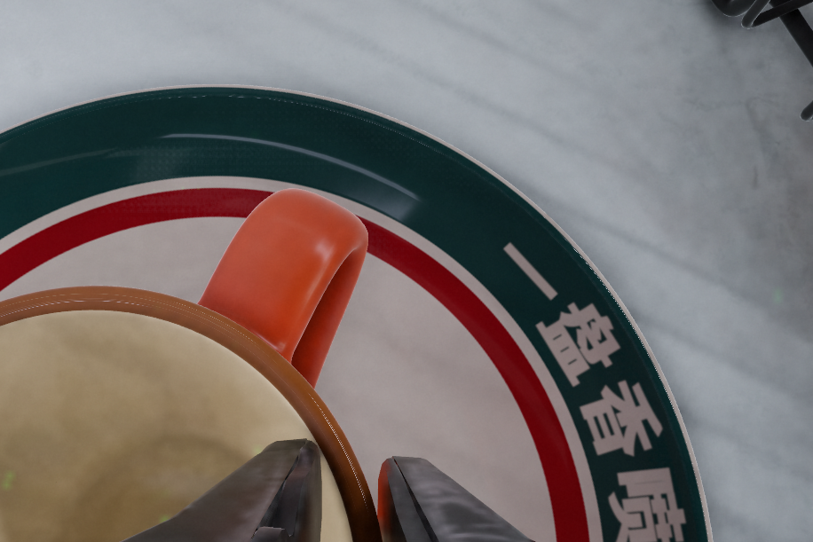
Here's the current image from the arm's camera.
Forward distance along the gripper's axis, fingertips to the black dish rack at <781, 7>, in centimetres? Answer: 13.1 centimetres from the fingertips.
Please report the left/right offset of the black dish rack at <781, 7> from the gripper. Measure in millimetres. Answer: Roughly 97 millimetres to the right for the black dish rack at <781, 7>.
